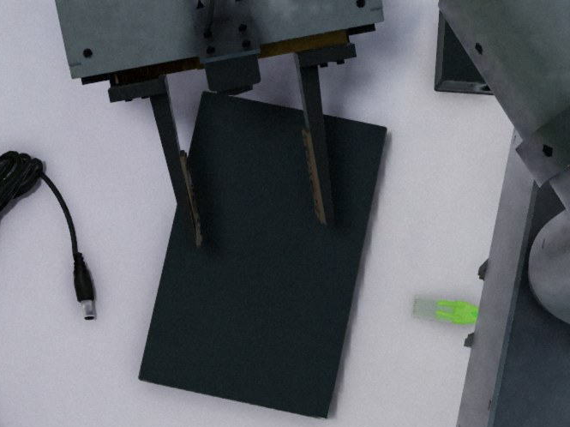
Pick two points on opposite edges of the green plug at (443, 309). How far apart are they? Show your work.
Actual size: about 3.1 cm
Endpoints: (412, 305), (471, 314)
Apparent size = sqrt((471 - 412)^2 + (314 - 305)^2) = 60 px
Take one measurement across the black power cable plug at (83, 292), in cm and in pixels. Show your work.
Actual size: about 3.7 cm
Endpoints: (78, 253), (88, 319)
Apparent size = sqrt((88 - 78)^2 + (319 - 253)^2) = 67 px
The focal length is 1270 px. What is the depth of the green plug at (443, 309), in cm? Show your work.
Depth = focal length * actual size / apparent size = 1270 * 3.1 / 60 = 65.6 cm
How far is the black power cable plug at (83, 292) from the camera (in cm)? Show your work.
Depth = focal length * actual size / apparent size = 1270 * 3.7 / 67 = 70.1 cm
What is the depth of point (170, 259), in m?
0.668
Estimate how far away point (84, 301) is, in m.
0.683
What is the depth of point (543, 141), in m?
0.336
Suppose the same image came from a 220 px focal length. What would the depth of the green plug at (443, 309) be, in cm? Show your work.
Depth = focal length * actual size / apparent size = 220 * 3.1 / 60 = 11.4 cm
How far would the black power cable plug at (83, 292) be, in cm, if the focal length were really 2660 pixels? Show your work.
Depth = focal length * actual size / apparent size = 2660 * 3.7 / 67 = 146.9 cm
